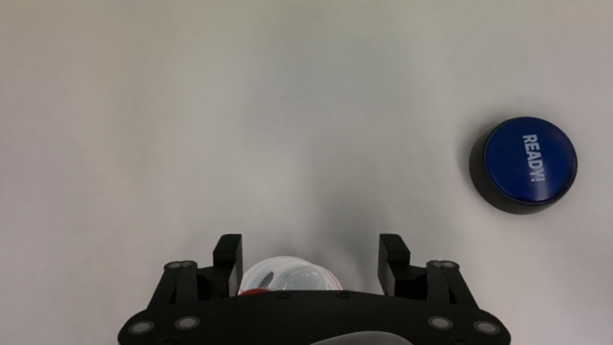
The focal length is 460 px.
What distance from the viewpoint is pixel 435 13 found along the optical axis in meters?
0.460

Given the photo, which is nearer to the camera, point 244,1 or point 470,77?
point 470,77

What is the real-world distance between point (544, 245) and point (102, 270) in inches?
16.07

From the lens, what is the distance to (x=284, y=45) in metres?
0.467

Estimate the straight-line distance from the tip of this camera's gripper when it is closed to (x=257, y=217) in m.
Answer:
0.264

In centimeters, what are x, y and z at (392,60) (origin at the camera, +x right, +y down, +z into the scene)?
(8.5, -11.1, 45.3)

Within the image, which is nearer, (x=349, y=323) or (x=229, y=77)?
(x=349, y=323)

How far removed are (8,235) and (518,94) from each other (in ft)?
1.691

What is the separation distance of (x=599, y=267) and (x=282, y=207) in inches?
11.22

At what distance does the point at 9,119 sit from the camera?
0.477 m

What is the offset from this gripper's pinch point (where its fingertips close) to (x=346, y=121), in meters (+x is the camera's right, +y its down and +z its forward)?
(0.037, -0.083, 0.271)

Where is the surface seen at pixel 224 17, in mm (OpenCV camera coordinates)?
(-86, -162, 480)

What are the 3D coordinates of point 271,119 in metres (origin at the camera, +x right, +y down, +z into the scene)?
(-0.034, -0.053, 0.452)

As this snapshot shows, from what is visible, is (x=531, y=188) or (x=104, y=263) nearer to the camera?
(x=531, y=188)

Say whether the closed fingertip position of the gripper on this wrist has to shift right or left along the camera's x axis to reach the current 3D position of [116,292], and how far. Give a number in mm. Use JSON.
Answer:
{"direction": "left", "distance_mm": 180}

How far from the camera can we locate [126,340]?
3.98 inches

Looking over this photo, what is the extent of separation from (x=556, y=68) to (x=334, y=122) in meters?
0.219

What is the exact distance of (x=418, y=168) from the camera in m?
0.429

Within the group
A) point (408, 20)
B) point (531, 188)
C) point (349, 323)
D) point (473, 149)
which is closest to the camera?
point (349, 323)

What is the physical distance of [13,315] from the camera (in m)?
0.434

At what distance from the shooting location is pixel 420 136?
435 millimetres

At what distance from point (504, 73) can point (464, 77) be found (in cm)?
3.8

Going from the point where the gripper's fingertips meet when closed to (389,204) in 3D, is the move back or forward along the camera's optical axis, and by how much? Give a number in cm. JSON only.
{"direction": "forward", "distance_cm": 25.1}

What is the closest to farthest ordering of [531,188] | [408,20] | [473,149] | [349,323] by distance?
1. [349,323]
2. [531,188]
3. [473,149]
4. [408,20]

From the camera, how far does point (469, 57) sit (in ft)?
1.466

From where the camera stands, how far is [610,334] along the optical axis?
38.6 cm

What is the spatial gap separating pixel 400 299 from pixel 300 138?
33.4 cm
